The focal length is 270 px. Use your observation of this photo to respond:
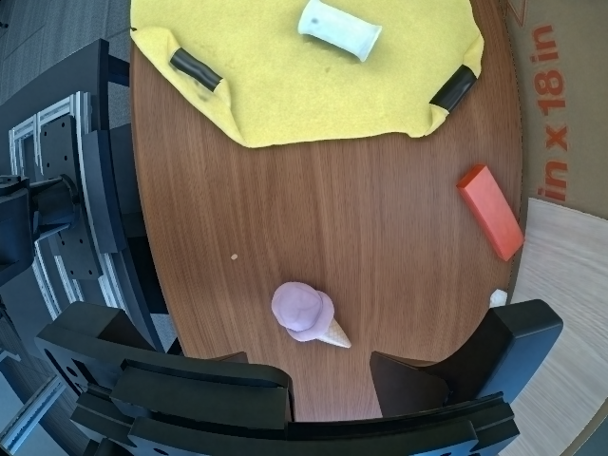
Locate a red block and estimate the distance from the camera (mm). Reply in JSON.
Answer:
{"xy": [502, 234], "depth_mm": 188}

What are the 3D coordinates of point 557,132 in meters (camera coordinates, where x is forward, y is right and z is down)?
(0.142, 0.204, -0.077)

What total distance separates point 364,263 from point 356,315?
50 mm

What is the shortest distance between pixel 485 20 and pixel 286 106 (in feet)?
0.65

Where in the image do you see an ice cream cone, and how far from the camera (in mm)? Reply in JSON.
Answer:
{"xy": [314, 308], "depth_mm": 183}

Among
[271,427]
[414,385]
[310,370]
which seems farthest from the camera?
[310,370]

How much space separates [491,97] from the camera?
0.17 meters

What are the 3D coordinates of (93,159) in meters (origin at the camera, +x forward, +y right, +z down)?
(0.230, -0.232, -0.076)

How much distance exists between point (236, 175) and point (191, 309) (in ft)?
0.42

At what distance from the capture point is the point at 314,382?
247 millimetres

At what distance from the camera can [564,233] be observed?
149 millimetres

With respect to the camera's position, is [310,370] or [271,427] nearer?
[271,427]

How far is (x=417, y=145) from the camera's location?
0.606ft

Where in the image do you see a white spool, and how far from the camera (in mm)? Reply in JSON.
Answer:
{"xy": [323, 21], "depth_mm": 137}

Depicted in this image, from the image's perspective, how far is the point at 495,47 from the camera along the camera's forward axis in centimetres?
15.7

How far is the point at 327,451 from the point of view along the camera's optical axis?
0.03 m

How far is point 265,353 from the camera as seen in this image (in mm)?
237

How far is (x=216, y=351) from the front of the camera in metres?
0.24

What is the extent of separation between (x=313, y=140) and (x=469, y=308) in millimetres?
212

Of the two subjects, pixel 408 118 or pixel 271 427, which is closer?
pixel 271 427
